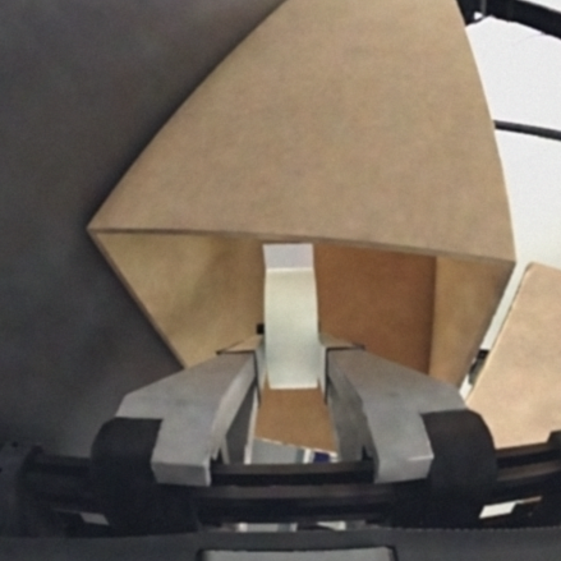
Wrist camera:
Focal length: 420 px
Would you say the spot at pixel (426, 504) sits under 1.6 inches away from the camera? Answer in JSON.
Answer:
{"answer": false}
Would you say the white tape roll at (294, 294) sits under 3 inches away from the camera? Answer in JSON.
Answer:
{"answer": false}
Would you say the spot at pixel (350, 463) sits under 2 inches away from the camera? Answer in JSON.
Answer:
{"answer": false}
